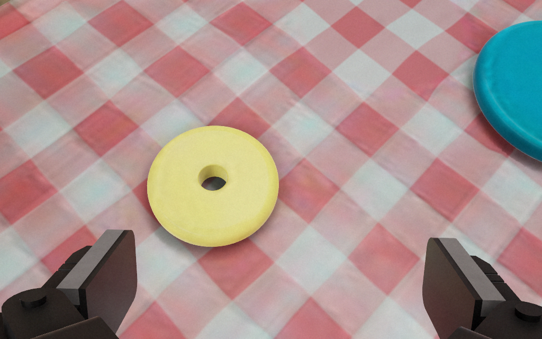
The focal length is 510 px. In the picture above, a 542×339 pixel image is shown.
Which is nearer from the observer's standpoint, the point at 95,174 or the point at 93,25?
the point at 95,174

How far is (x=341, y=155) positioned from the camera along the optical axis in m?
0.320

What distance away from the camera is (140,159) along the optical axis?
1.027 ft

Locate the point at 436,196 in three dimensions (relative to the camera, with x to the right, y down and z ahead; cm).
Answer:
(10.0, 1.7, 30.9)

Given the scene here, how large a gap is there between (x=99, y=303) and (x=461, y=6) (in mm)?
360

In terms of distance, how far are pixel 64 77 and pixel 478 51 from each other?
28.9cm

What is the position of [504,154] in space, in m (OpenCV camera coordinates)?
(0.149, -0.010, 0.326)

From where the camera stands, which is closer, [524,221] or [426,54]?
[524,221]

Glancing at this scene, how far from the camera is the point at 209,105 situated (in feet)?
1.093

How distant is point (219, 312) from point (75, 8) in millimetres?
241

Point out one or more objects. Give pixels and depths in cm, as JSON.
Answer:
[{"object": "yellow disc", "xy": [175, 197], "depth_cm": 28.3}]

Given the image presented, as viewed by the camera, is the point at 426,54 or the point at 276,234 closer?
the point at 276,234

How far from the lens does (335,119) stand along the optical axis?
0.333 m

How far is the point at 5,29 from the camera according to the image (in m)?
0.355

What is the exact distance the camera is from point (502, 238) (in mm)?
299

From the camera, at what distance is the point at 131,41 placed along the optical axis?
356 millimetres

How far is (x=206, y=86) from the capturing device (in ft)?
1.110

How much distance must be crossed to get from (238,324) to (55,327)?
0.596 ft
